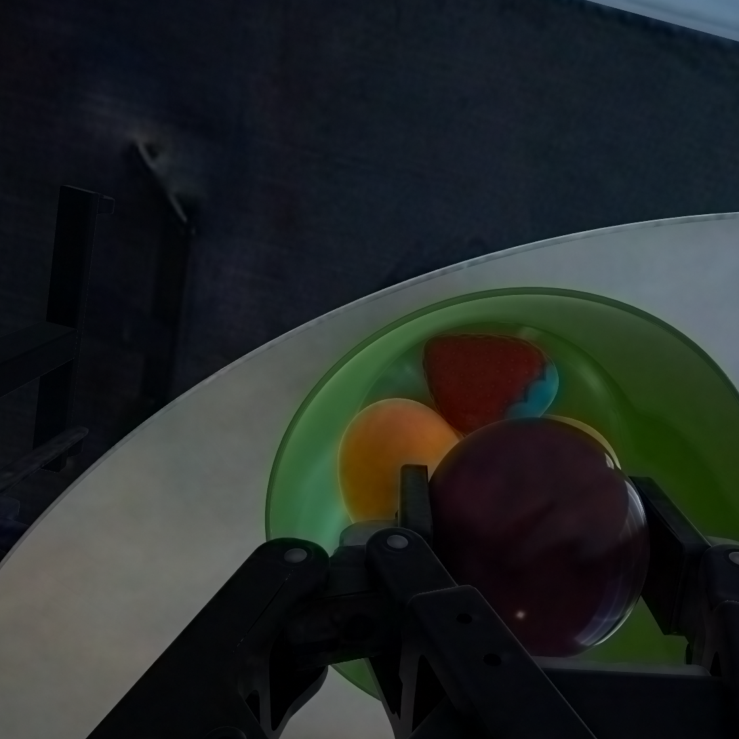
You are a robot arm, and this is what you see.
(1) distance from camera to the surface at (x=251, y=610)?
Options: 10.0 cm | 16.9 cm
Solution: 10.0 cm
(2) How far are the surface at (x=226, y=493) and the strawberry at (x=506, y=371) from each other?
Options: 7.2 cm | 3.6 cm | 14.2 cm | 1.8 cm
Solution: 14.2 cm
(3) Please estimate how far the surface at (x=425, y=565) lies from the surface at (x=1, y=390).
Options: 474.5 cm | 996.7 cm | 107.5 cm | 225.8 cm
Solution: 107.5 cm
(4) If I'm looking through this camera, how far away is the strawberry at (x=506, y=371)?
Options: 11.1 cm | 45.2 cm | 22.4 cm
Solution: 22.4 cm
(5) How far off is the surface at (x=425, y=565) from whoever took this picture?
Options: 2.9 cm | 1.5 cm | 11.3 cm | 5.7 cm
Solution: 11.3 cm
